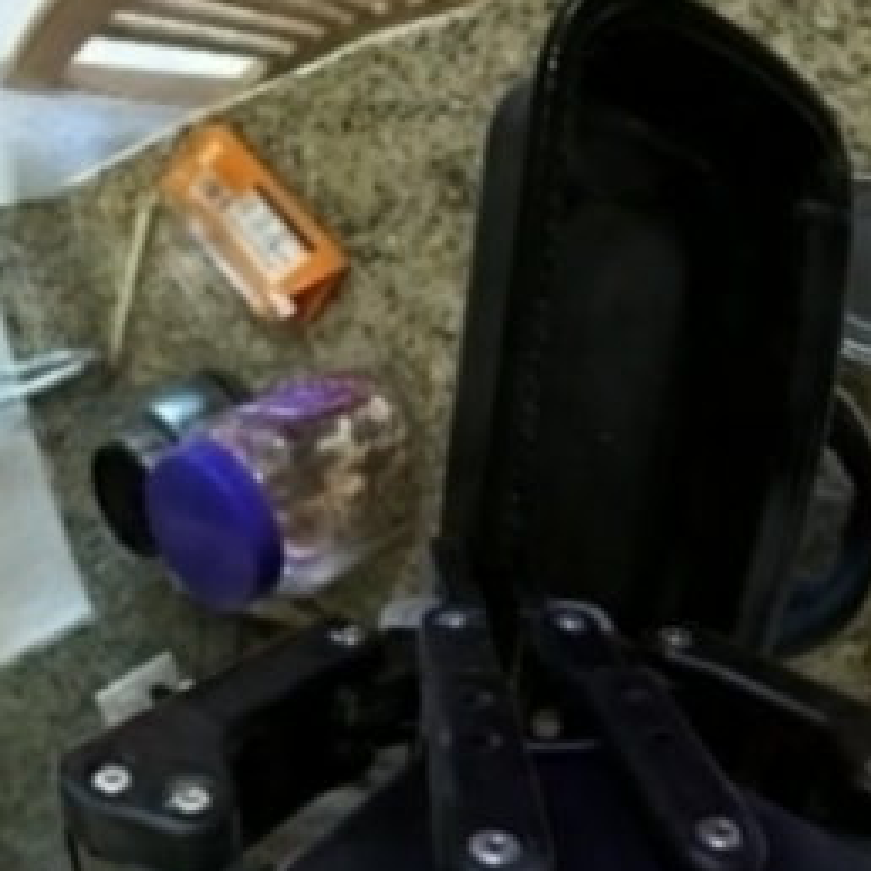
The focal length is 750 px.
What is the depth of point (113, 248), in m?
0.73
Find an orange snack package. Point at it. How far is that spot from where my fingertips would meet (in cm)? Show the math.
Where the fingertips would meet: pixel (472, 578), depth ≈ 17.1 cm
Orange snack package: pixel (254, 207), depth ≈ 55.9 cm
Ahead = object depth - fingertip depth = 55.9 - 17.1 = 38.8 cm
Right of the fingertips ≈ -10.3 cm
Down from the fingertips ≈ -22.0 cm
Straight-line distance = sqrt(ahead^2 + right^2 + down^2) = sqrt(38.8^2 + (-10.3)^2 + (-22.0)^2) = 45.8 cm
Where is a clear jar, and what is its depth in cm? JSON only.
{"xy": [349, 443], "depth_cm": 49.8}
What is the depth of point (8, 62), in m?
0.63
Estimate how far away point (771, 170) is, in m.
0.20
